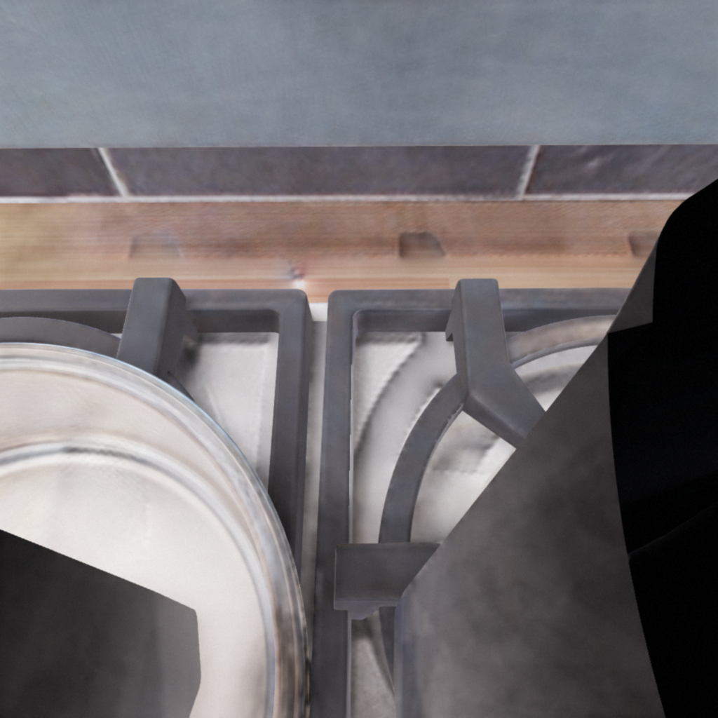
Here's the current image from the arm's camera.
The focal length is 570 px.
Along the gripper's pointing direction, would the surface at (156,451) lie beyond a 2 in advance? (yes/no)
no

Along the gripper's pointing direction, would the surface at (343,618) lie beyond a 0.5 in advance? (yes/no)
yes

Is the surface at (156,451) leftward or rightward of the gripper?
For the surface at (156,451), it's left.

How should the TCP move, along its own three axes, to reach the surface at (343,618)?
Go 0.2 in right, 0.6 in down and 1.0 in forward.

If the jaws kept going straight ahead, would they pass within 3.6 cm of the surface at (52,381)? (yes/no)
no

